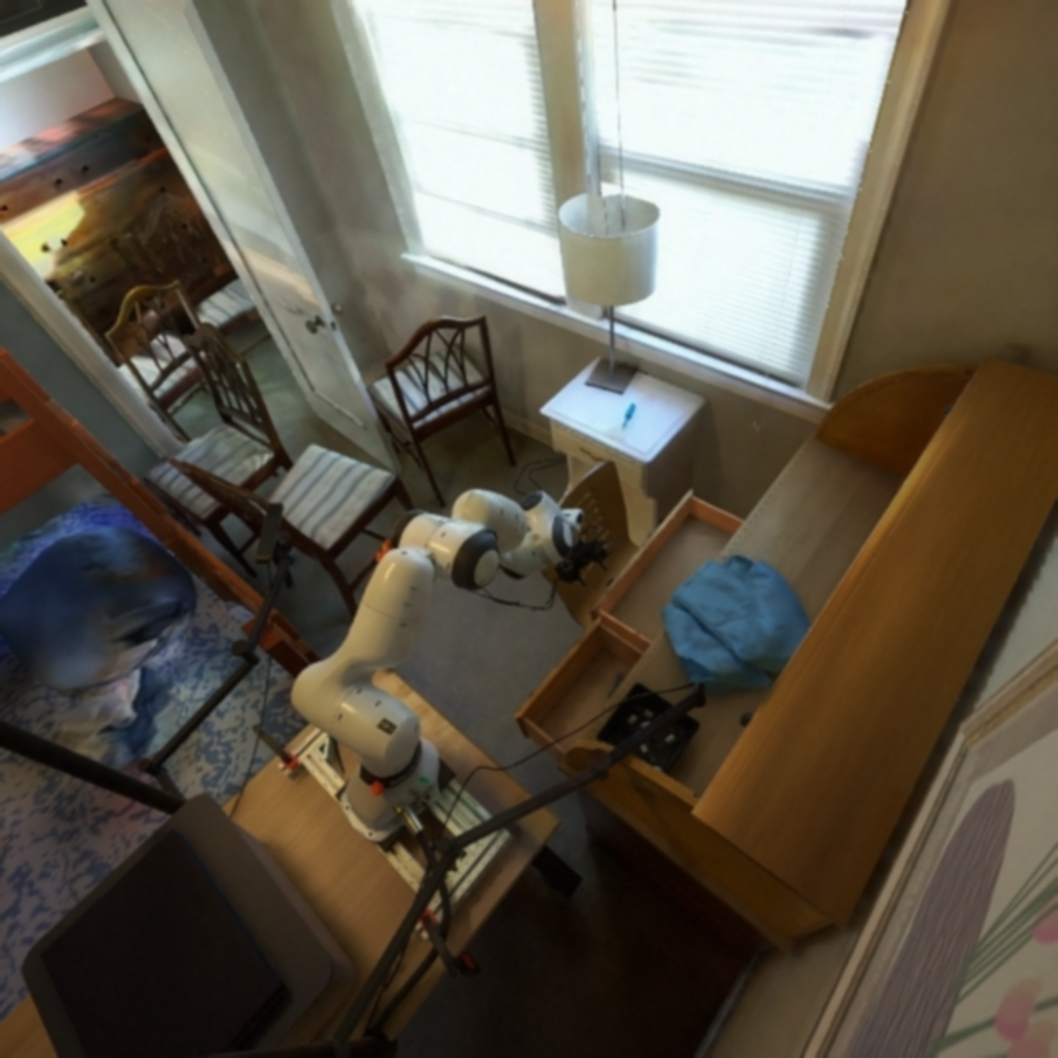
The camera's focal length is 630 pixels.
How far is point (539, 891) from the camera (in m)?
1.98
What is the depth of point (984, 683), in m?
1.04
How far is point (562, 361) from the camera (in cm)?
262.1
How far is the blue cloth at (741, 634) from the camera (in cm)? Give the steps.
True size ≈ 35.2 cm
Edges: (707, 562), (766, 687)
Apparent size = √((766 − 707)² + (687 − 562)²) = 138 px
Distance = focal length × true size / apparent size = 630 × 35.2 / 138 = 160.7 cm
